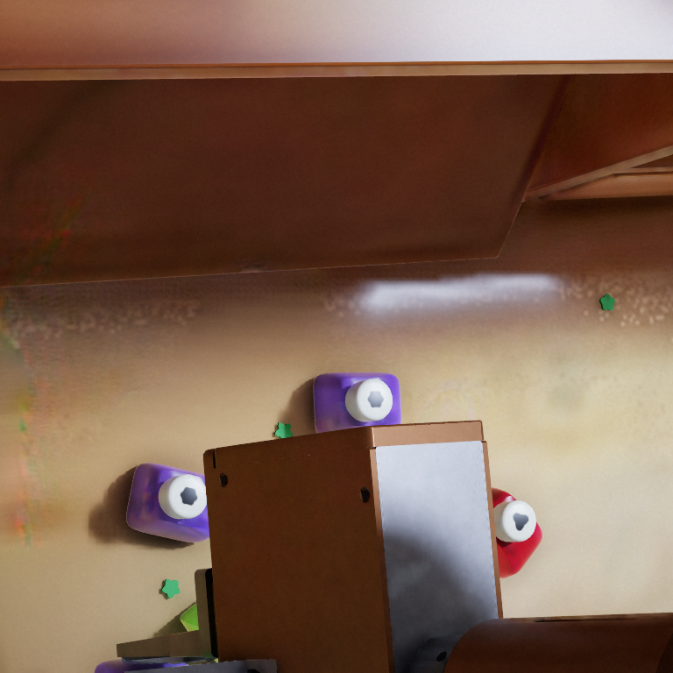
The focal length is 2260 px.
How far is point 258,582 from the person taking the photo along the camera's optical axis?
67.1cm

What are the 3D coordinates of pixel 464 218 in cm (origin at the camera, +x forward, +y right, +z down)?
(86.8, 4.9, -4.5)

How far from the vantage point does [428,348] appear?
876mm

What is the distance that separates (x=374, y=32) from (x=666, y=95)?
0.226m

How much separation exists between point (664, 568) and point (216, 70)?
16.29 inches

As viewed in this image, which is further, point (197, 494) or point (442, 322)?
point (442, 322)

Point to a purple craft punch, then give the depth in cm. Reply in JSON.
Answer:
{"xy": [160, 510], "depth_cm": 79.6}

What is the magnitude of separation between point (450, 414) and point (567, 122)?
0.123 m

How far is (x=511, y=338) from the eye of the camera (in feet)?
2.929

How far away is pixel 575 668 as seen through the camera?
568 millimetres

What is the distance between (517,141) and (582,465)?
5.46 inches

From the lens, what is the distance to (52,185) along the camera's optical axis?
0.775 m

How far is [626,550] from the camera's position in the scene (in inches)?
35.66

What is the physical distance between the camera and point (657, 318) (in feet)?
3.034

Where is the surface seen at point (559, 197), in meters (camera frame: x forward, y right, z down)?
(0.900, 0.089, -0.055)

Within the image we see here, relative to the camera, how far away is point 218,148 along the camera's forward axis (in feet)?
2.600

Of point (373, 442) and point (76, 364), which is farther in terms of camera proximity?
point (76, 364)

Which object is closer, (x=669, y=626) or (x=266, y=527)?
(x=669, y=626)
